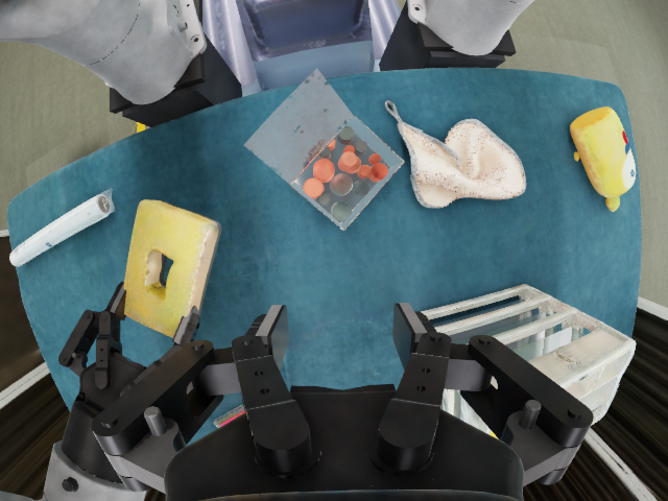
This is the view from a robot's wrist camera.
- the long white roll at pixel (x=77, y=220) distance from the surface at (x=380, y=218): 18.8 inches
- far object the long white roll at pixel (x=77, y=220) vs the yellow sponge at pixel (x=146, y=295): The long white roll
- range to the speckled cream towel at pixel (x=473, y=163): 15.4 inches
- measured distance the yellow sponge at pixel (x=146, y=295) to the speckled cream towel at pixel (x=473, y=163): 16.6 inches
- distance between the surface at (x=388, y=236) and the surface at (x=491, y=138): 8.2 inches
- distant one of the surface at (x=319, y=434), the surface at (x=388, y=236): The surface at (x=388, y=236)
